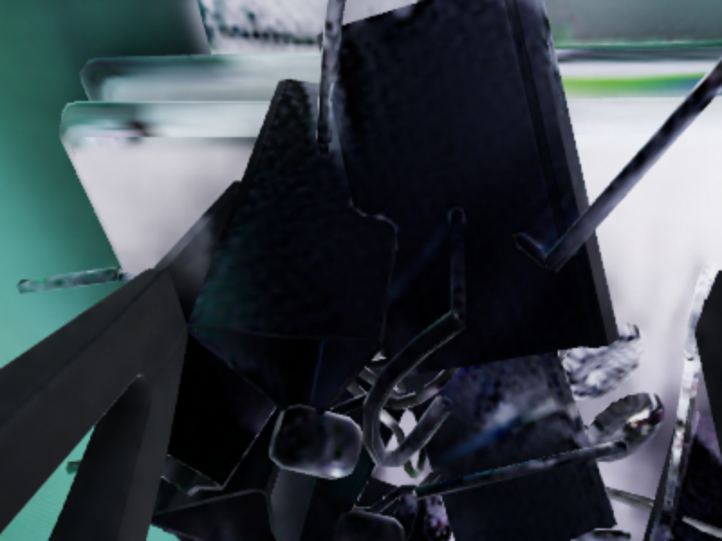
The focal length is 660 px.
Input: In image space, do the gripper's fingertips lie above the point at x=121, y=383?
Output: yep
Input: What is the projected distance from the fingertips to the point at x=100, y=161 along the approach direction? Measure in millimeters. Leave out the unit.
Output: 35
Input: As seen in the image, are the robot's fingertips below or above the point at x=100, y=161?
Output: below
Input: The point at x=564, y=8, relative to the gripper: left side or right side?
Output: right
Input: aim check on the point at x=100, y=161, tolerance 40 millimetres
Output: nope
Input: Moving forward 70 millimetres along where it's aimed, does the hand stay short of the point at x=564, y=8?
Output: nope
